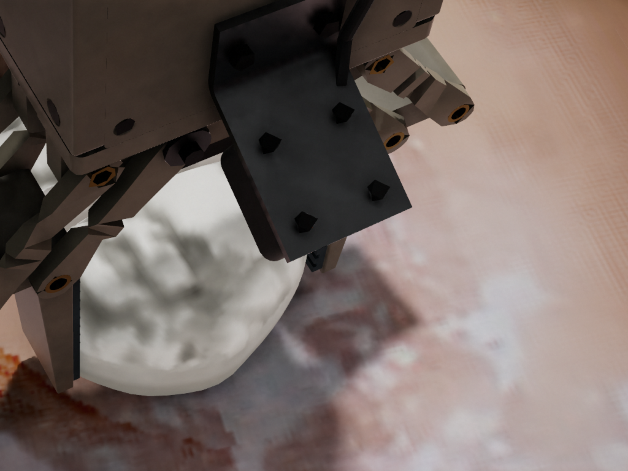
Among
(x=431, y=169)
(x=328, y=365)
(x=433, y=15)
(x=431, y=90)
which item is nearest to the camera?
(x=433, y=15)

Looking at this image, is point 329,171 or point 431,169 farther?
point 431,169

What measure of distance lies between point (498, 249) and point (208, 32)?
17.5cm

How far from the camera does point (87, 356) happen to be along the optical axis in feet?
1.22

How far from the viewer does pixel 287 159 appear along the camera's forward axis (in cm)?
28.6

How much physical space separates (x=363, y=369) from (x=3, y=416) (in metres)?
0.09

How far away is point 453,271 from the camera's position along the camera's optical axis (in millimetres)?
421

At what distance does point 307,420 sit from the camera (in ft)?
1.27

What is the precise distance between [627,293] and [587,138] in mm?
58

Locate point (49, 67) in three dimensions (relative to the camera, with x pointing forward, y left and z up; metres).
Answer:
(0.272, 0.047, 0.030)

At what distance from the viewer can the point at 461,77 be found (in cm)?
47.0

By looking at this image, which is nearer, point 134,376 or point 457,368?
point 134,376

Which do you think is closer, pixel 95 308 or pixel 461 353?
pixel 95 308

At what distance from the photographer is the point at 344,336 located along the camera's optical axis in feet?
1.33

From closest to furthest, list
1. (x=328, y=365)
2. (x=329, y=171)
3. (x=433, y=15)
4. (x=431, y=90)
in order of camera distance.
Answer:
(x=329, y=171) → (x=433, y=15) → (x=431, y=90) → (x=328, y=365)

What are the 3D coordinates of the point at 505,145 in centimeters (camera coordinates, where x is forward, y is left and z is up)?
(45.3, -5.6, 2.6)

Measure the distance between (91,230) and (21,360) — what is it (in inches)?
3.61

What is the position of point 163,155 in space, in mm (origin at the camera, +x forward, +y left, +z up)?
(304, 30, 16)

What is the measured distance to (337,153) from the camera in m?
0.29

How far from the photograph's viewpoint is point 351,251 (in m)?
0.42

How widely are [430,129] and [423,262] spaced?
0.05 meters

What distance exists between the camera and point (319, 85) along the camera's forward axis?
0.29 meters
